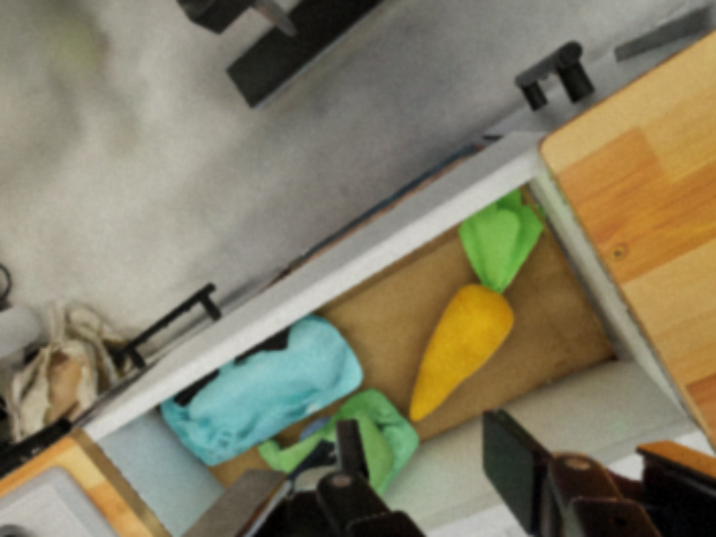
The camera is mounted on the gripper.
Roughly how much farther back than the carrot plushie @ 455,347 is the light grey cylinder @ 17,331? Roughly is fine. about 23 inches
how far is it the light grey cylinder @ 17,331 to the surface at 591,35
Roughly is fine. about 41 inches
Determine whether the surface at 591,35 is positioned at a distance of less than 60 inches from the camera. yes
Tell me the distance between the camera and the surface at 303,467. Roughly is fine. about 14 inches
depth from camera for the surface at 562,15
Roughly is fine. about 29 inches
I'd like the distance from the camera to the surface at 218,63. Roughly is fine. about 32 inches
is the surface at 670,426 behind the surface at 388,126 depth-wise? no
